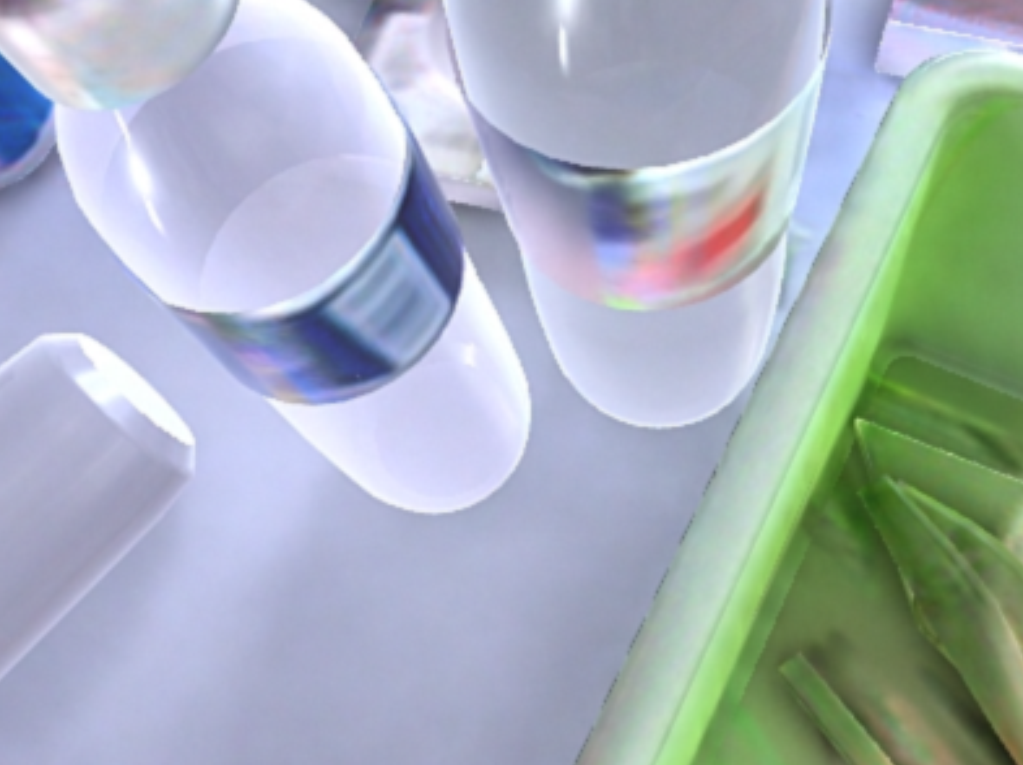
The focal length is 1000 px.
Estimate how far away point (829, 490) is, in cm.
27.5
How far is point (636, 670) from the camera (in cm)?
16.4
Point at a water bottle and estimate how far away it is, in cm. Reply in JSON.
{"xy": [266, 92], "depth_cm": 14.1}
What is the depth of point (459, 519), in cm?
29.7
